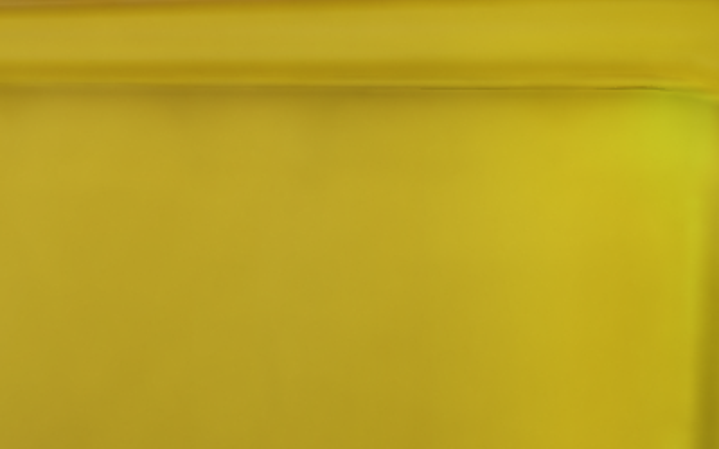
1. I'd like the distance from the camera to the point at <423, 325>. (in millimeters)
Seen from the camera, the point at <423, 325> lies at a depth of 76 millimeters.
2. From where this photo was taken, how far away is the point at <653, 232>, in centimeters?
The z-distance from the camera to the point at <653, 232> is 6.9 centimeters.
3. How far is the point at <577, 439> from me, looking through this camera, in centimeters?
From the viewpoint of this photo, the point at <577, 439> is 7.3 centimeters away.
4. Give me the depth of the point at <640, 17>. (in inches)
The range from the camera to the point at <640, 17> is 2.5 inches.
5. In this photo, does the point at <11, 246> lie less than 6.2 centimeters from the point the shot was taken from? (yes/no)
No
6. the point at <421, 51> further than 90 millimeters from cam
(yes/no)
No
